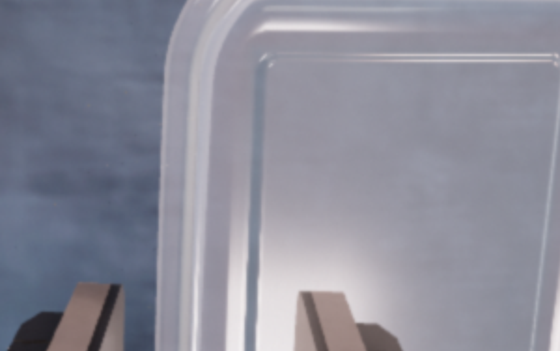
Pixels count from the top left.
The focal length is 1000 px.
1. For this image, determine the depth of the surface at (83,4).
17.9 cm
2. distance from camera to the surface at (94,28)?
18.1 cm
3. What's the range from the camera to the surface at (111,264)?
19.3 cm
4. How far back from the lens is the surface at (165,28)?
18.4 cm
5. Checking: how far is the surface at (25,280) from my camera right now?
19.0 cm
